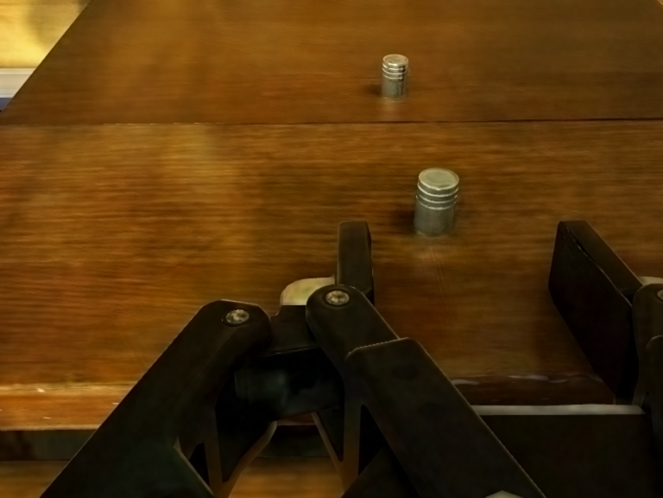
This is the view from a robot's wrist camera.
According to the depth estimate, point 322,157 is 22.2cm from the camera.
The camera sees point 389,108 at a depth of 29.2cm.
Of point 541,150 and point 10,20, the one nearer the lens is point 541,150.
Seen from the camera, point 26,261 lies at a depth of 18.0cm.
